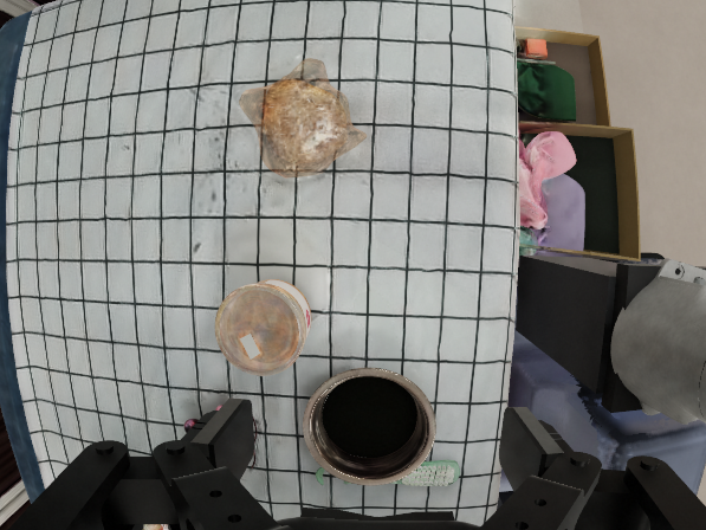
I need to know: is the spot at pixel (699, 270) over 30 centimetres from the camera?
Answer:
Yes
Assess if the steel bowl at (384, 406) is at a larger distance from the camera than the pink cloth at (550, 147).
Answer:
No
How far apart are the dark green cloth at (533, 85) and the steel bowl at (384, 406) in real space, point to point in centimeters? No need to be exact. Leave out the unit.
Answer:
72
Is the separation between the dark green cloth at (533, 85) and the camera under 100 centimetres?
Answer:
Yes
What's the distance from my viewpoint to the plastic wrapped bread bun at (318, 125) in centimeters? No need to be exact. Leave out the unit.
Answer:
40
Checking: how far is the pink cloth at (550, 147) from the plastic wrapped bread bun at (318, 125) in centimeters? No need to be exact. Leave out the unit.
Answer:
56
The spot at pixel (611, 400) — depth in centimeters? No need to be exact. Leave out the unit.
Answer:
42
